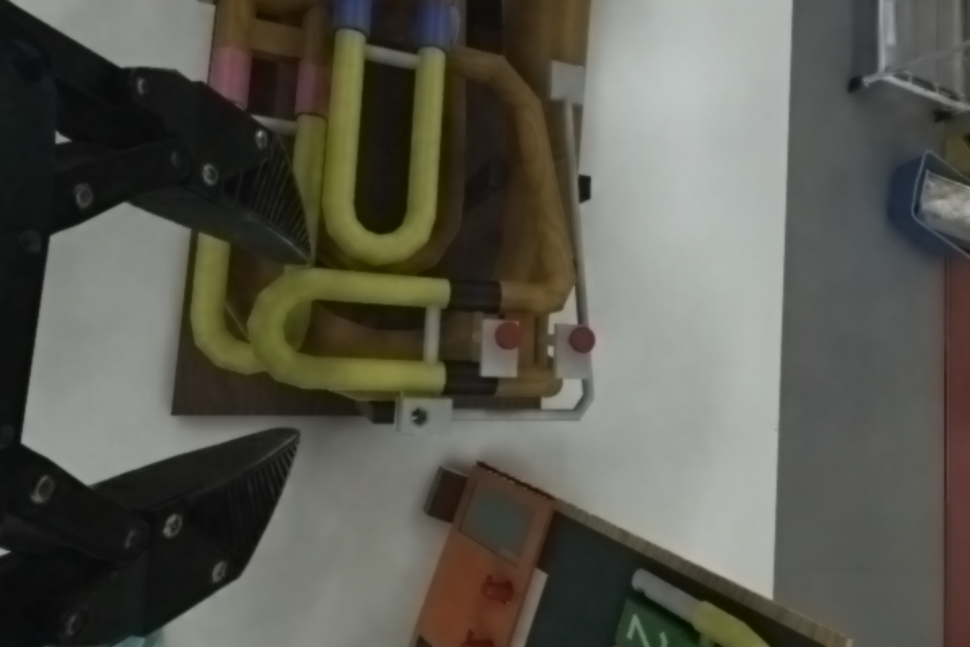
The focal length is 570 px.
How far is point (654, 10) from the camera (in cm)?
47.4
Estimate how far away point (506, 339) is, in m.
0.201
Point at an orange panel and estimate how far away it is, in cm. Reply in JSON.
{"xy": [491, 536], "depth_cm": 33.7}
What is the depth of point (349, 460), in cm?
35.7
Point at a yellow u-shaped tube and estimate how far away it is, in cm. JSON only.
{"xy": [374, 288], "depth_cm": 22.0}
